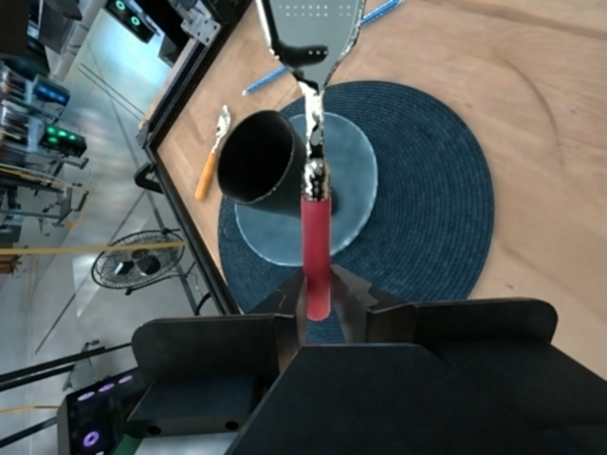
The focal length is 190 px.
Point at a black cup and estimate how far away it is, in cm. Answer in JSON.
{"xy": [275, 163], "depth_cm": 20.8}
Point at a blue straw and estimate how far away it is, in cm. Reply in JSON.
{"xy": [376, 14], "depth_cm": 26.9}
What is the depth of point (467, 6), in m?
0.223
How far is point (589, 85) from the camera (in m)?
0.168
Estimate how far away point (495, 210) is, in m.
0.183
